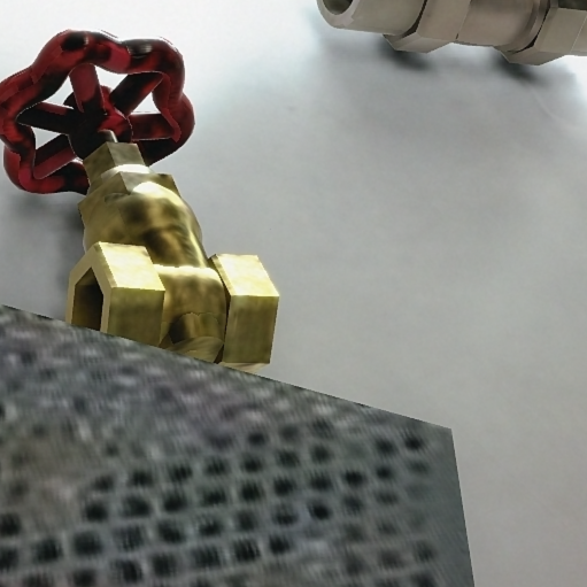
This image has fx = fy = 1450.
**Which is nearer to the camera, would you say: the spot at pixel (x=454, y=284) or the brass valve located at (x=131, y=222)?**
brass valve located at (x=131, y=222)

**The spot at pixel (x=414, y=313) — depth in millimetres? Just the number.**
337

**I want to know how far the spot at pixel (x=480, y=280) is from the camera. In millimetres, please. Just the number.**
359

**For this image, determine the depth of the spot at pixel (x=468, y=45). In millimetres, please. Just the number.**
457

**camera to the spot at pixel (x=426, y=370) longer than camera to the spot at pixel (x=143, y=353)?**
Yes.

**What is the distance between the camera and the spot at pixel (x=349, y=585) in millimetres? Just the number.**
199

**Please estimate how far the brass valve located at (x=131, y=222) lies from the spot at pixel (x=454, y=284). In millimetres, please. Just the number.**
100

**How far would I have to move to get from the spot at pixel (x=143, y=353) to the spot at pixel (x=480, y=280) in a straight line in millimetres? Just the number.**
152

